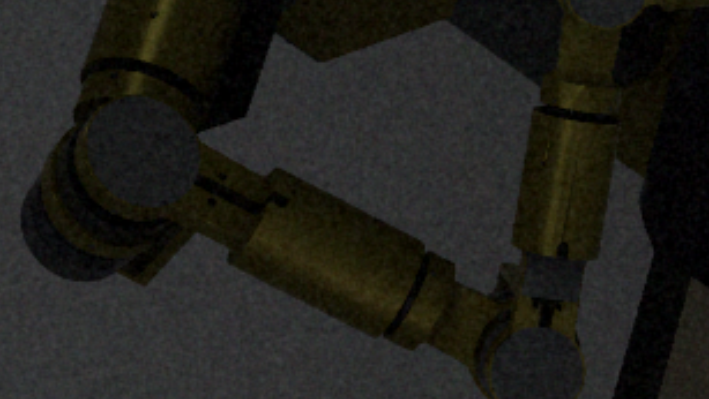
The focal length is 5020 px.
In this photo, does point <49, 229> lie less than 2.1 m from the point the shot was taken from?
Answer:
No.
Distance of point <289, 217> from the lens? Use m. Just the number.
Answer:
3.71
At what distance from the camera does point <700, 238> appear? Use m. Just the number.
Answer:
3.91
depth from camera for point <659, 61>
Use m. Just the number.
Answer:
4.10
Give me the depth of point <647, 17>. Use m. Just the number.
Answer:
4.10
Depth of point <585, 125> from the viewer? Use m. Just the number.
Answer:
3.67
